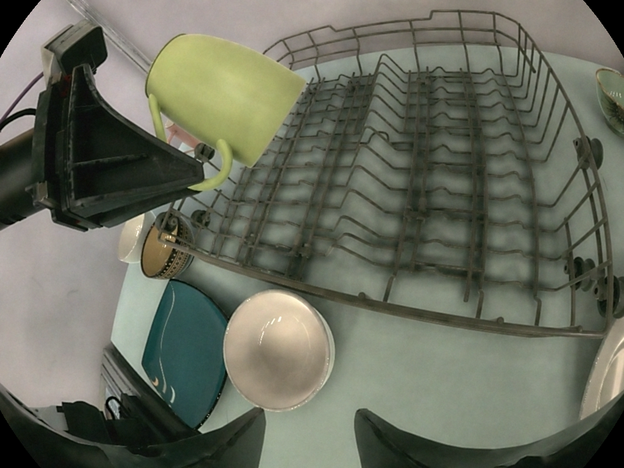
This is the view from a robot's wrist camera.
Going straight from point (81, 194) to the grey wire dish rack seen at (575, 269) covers 35.0 centimetres.
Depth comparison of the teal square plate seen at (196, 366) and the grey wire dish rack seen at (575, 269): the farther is the teal square plate.
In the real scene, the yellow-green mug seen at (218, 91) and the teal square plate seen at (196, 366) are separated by 32.1 centimetres, point to point.
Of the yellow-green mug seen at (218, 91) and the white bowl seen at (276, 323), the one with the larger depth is the white bowl.
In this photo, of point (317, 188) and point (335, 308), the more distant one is point (317, 188).
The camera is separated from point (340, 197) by 29.1 centimetres.
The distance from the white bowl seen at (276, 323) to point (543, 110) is 44.9 centimetres.
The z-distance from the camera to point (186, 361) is 28.6 centimetres.
